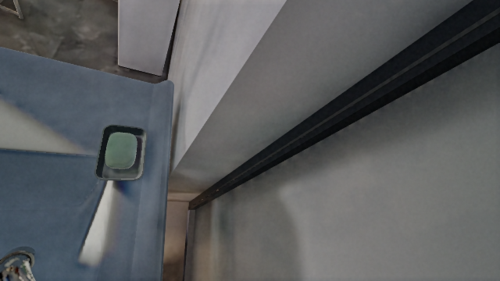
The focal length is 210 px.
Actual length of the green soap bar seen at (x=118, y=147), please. approx. 3.2 in
